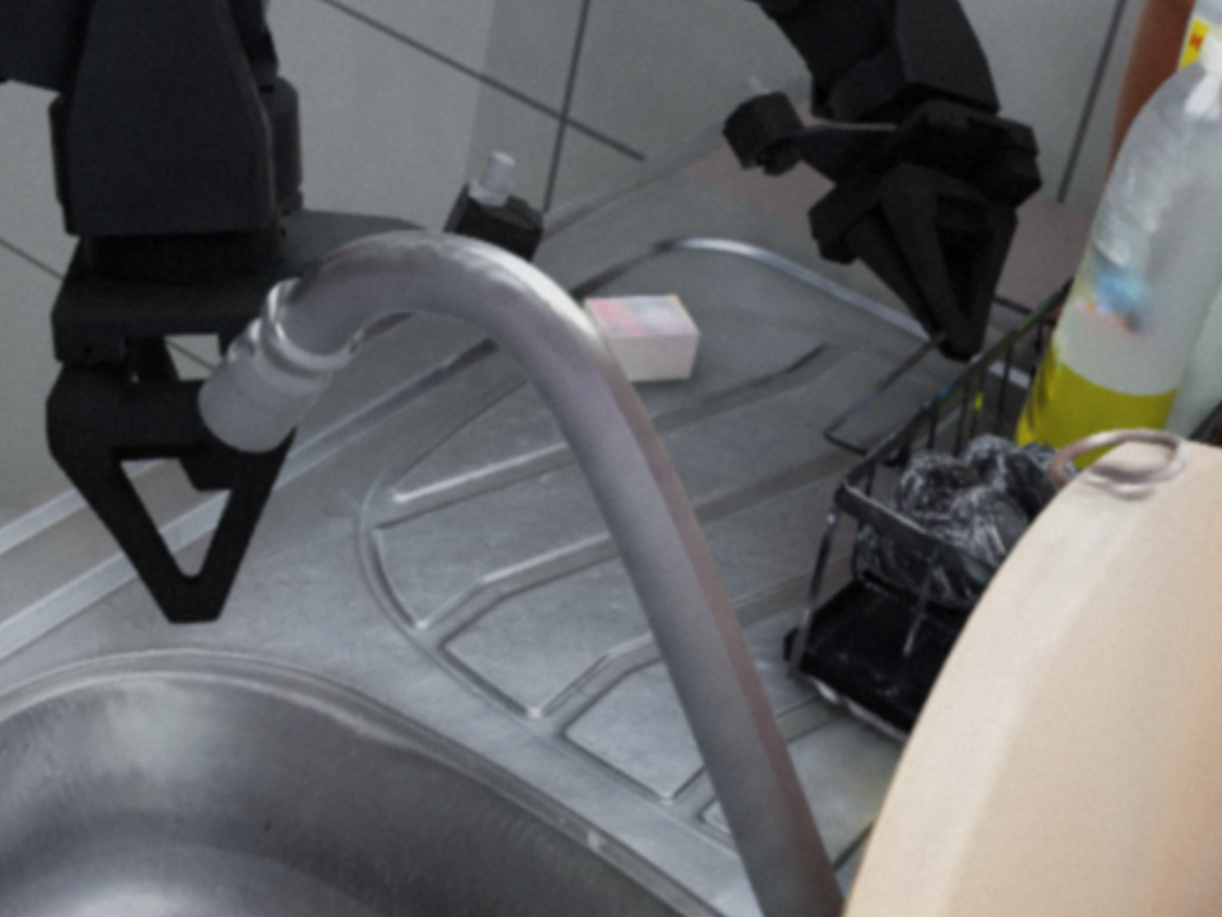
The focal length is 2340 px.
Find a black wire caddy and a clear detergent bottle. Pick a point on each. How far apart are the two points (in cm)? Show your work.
Black wire caddy: at (840, 651), depth ≈ 94.3 cm
Clear detergent bottle: at (1128, 292), depth ≈ 92.3 cm
Difference in the image plane ≈ 18.5 cm
Depth difference = 94.3 - 92.3 = 2.0 cm
Distance = sqrt(difference in the image plane^2 + depth difference^2) = sqrt(18.5^2 + 2.0^2) = 18.6 cm
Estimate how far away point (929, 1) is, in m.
1.127
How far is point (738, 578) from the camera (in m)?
0.975
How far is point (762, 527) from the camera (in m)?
1.009
